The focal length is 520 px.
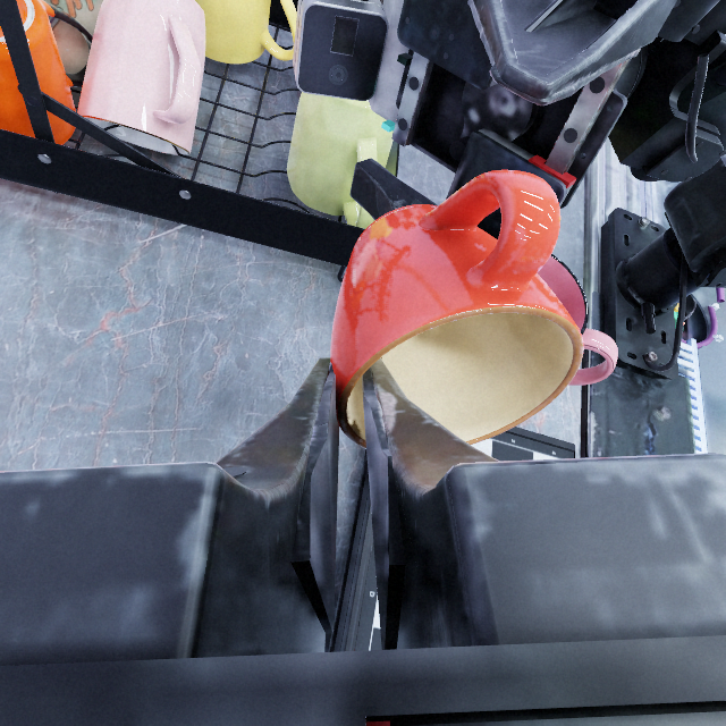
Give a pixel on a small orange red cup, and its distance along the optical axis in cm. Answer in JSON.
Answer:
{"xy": [446, 342], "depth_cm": 17.4}

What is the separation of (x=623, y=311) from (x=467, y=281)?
18.39 inches

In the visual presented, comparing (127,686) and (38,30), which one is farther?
(38,30)

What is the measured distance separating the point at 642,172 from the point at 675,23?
0.099 meters

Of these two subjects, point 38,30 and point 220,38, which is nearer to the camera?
point 38,30

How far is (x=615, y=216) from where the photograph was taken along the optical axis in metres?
0.575

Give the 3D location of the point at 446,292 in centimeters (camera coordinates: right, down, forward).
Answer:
(1.8, -1.5, 11.4)

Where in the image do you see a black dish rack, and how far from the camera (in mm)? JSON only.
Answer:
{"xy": [315, 237], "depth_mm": 410}

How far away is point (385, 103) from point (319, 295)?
0.202 m

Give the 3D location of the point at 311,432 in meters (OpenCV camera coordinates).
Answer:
(-0.009, 0.012, 0.093)

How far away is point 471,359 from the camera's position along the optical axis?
0.170 meters

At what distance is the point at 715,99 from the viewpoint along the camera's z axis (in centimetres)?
27.4

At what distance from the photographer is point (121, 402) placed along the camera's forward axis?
0.370m

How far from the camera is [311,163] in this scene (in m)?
0.417

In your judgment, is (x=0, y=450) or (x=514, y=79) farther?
(x=0, y=450)

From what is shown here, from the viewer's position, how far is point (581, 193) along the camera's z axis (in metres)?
0.613

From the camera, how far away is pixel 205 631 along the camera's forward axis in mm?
32

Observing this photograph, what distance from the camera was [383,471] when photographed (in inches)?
3.40

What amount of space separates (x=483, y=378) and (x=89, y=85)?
15.19 inches
